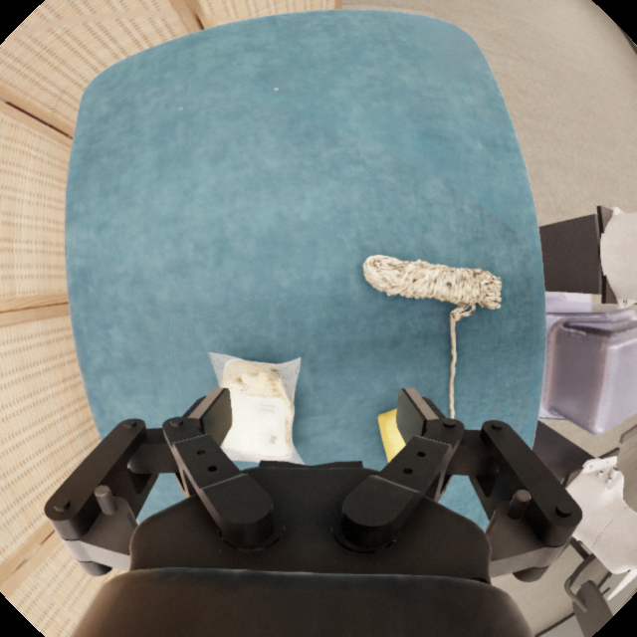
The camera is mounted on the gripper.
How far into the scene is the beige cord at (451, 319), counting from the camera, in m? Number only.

0.314

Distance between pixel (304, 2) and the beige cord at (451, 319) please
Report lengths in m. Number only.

1.045

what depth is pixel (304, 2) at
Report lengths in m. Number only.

0.519

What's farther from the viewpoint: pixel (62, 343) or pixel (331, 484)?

pixel (62, 343)

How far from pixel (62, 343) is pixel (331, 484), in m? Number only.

0.819

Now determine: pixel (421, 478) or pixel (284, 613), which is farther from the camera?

pixel (421, 478)

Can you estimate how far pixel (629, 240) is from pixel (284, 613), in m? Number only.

0.566

